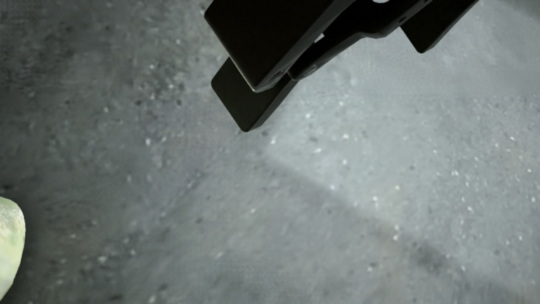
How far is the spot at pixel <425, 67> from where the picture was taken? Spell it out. five hundred sixty-three millimetres
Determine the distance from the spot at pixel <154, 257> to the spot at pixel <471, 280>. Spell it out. one hundred fifty-five millimetres
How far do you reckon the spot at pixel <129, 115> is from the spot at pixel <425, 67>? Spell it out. one hundred sixty-eight millimetres
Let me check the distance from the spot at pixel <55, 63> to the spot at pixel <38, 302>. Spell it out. one hundred nineteen millimetres
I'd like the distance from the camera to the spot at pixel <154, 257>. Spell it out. four hundred fifty-seven millimetres
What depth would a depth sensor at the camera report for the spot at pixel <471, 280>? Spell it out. five hundred four millimetres
